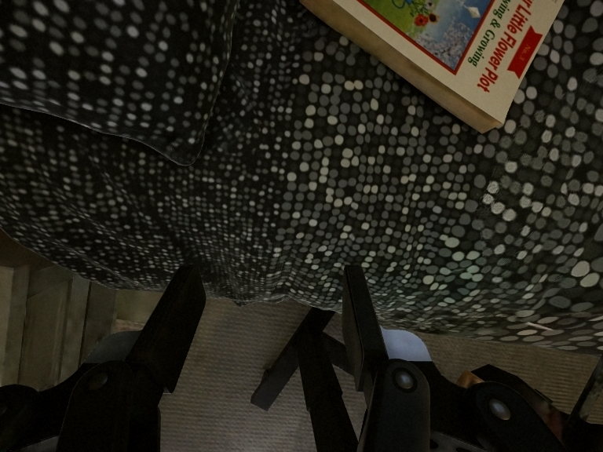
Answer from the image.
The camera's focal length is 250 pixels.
gripper tip distance to the surface at <557, 184>	12 in
the surface at <34, 384> L/R of the jaws	left
range to the surface at <367, 212> from gripper tips	6 in
camera range to the surface at <34, 384>	13 in
